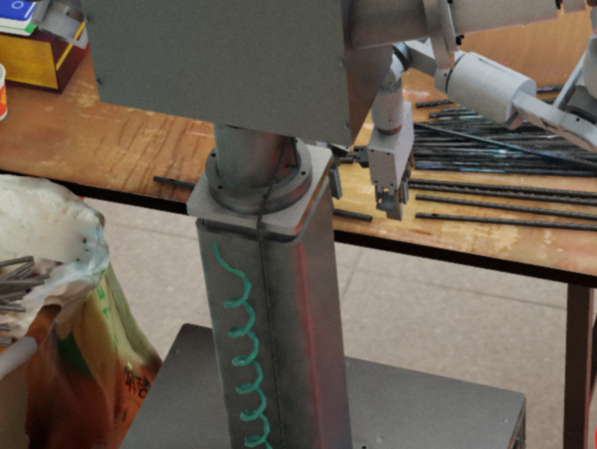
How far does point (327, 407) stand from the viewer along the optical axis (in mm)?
2813

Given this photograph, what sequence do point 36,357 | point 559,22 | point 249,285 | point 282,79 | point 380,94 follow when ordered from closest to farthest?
point 282,79
point 249,285
point 380,94
point 36,357
point 559,22

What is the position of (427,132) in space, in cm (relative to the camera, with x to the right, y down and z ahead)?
(20.2, -14.4, 318.3)

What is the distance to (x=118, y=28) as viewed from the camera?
7.703 feet

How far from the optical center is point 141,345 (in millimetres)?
3374

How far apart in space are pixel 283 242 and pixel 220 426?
0.62m

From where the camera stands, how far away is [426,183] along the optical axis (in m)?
3.11

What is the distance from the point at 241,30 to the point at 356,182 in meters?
0.87

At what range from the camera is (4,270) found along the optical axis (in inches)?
128.15

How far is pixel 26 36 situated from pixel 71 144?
0.19 m

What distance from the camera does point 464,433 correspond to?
3040 mm

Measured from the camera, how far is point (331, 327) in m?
2.76

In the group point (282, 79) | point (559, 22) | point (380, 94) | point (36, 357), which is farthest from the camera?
point (559, 22)

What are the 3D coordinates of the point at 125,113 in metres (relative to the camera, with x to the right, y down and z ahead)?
(-0.279, -0.178, 3.286)

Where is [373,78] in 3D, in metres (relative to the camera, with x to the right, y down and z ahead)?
(0.089, -0.172, 2.390)

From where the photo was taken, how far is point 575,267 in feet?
9.73

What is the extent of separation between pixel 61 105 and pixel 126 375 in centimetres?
45.2

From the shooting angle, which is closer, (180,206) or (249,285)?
(249,285)

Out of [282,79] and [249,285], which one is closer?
[282,79]

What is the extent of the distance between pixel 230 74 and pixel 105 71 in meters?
0.17

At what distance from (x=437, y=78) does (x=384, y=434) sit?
0.64 meters

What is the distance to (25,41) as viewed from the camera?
3.27 m
